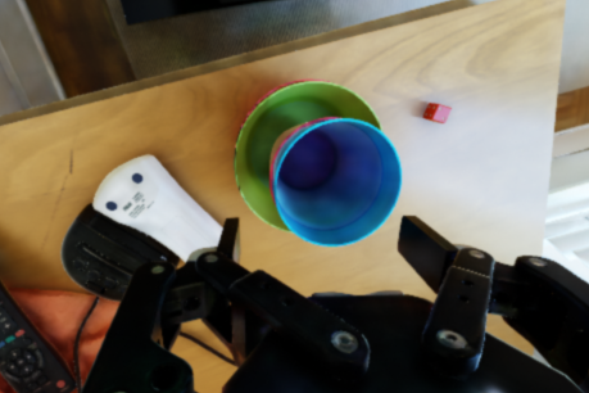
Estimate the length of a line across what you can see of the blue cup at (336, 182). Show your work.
Actual span: about 9.3 cm
Edge pixels: (273, 182), (401, 182)
Apparent span = 401 - 273 = 128 px
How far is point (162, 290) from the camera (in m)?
0.09
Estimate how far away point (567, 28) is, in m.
1.02
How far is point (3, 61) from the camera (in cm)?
74.4
